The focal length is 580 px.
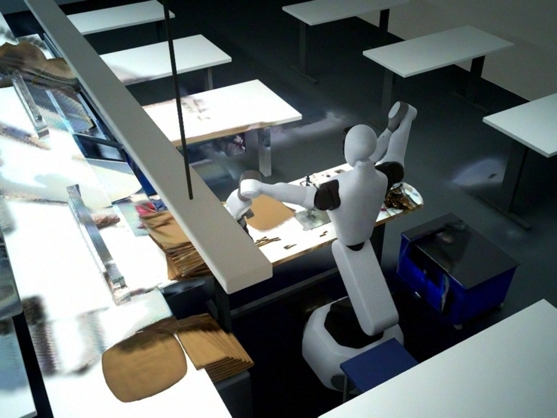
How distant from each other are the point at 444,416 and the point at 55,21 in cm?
213.7

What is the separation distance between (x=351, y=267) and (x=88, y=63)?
1.649 meters

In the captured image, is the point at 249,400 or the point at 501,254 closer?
the point at 249,400

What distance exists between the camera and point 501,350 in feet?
8.476

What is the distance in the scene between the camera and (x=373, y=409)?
2358mm

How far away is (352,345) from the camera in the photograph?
3.167 meters

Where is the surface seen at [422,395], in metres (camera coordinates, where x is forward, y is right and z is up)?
(2.405, 0.593, -0.770)

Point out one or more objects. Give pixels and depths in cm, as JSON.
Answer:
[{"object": "blue container", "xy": [410, 268], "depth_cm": 378.9}, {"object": "brown rounded fabric", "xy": [131, 368], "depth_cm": 245.0}]

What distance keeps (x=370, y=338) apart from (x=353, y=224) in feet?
2.497

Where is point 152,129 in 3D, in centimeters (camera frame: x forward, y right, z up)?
(149.5, -32.4, 20.3)

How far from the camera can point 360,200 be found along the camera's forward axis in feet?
8.942

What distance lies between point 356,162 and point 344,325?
103.8 centimetres

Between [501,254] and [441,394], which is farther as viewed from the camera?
[501,254]

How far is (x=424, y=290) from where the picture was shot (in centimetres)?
372.4

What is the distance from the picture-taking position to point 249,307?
3.608 metres

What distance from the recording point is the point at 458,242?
12.107ft

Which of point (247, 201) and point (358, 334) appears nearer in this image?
point (247, 201)

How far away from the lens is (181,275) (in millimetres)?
2921
